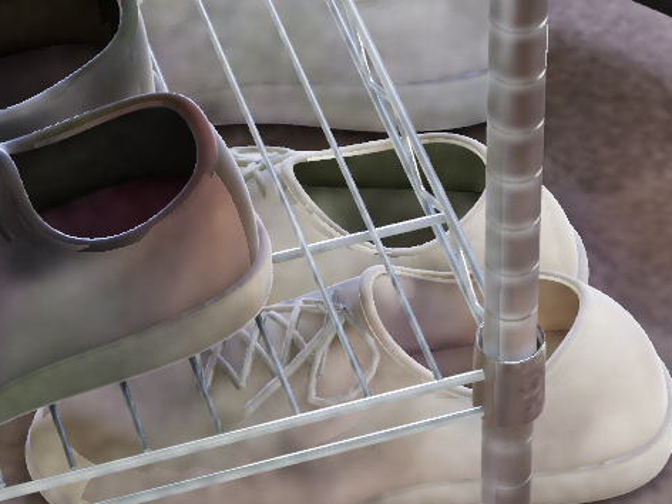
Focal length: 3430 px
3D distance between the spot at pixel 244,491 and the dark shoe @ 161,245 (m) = 0.2
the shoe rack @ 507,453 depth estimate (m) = 1.4
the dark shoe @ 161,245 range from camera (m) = 1.3
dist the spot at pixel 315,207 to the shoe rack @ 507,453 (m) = 0.2
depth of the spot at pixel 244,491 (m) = 1.5
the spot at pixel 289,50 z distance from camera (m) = 1.5
